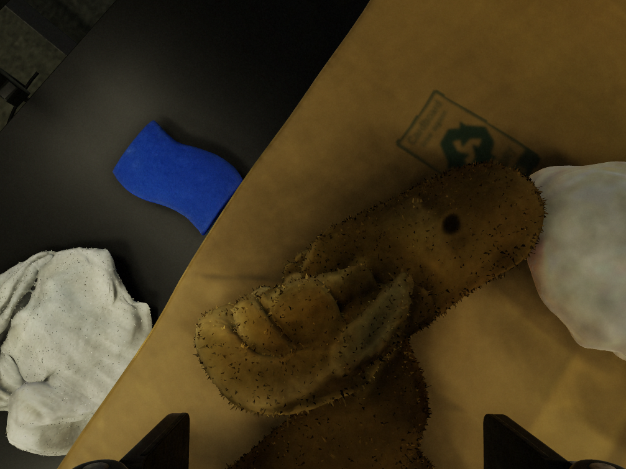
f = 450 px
Input: Distance of the spot at pixel (524, 369) from the lens? Measure in metres.
Output: 0.176 meters.
Input: Is the blue sponge at (163, 173) more in the foreground than the brown moose at (255, 353)? Reply YES or NO.
Output: NO.
Input: I want to know how far the spot at pixel (390, 320) is from the camera. Measure in metres.
Output: 0.113 meters.
Input: Compared with the spot at pixel (521, 239), is the spot at pixel (129, 146) farther from the camera? Reply YES or NO.
Output: YES.
